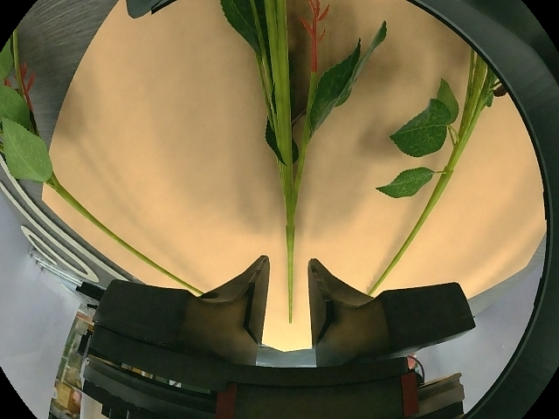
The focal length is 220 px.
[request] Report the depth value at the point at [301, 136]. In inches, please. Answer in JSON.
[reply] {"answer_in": 4.4}
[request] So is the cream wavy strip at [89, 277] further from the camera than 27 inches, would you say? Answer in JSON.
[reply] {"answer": false}
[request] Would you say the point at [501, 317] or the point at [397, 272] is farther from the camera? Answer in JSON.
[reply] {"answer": "point at [501, 317]"}
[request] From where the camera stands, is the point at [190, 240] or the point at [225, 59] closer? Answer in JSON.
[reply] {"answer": "point at [225, 59]"}
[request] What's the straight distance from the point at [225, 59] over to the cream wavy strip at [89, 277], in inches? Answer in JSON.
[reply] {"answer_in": 16.6}
